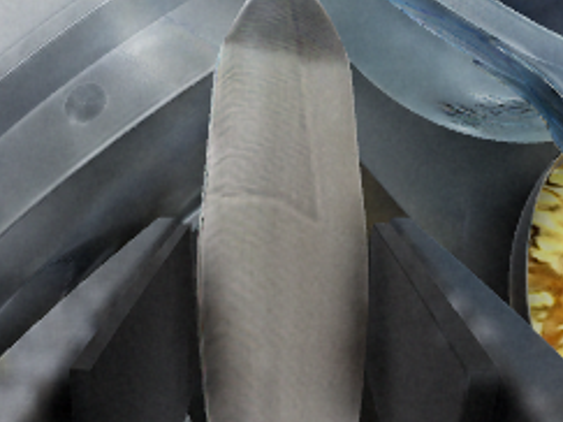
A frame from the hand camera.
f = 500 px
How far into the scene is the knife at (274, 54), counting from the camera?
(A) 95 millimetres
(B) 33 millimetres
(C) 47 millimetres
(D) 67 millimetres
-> (A) 95 millimetres
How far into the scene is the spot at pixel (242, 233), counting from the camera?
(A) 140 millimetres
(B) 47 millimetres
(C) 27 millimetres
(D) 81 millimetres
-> (D) 81 millimetres
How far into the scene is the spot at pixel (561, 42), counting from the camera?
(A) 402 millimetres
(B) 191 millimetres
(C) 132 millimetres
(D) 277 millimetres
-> (B) 191 millimetres
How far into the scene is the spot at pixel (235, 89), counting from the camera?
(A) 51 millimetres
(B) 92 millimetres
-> (B) 92 millimetres
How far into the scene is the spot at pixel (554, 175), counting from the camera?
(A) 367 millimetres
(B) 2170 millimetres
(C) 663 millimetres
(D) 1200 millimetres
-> (A) 367 millimetres
